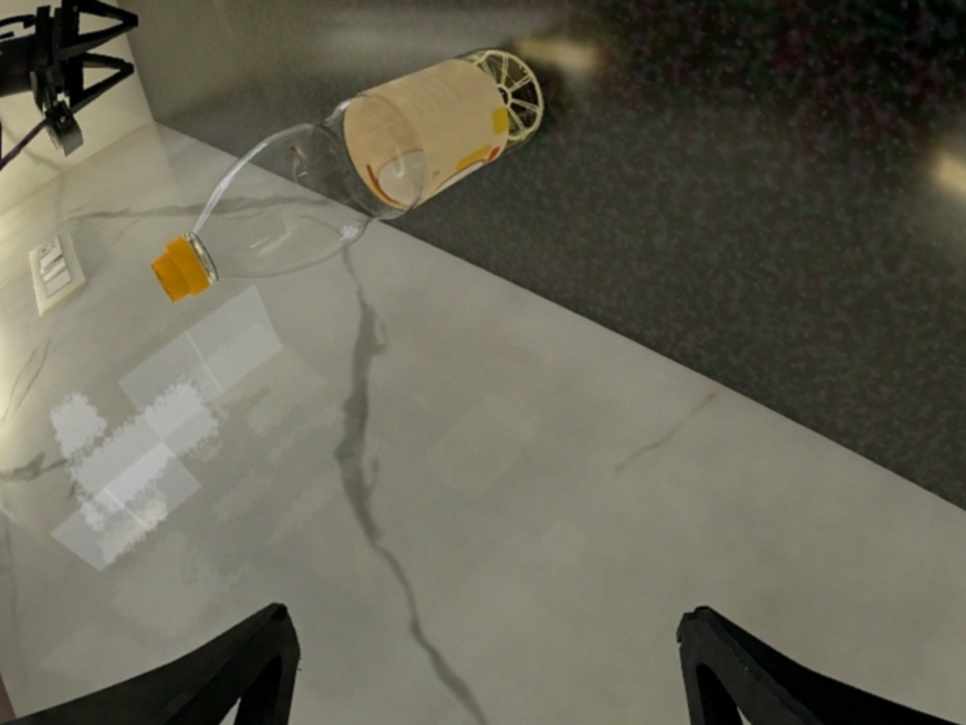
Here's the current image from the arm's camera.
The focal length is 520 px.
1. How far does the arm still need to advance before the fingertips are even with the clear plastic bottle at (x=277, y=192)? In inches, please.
6.3
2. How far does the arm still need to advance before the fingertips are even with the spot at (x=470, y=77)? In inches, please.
10.1
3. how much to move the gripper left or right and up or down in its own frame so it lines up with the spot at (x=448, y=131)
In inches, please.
1.0 left; 4.9 up
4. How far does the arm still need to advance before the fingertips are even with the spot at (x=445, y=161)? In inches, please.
9.1
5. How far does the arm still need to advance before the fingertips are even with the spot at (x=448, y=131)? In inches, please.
9.1
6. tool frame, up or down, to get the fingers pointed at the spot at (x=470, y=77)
up
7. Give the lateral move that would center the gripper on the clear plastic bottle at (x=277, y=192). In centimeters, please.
10.4 left
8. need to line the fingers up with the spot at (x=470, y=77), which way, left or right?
left
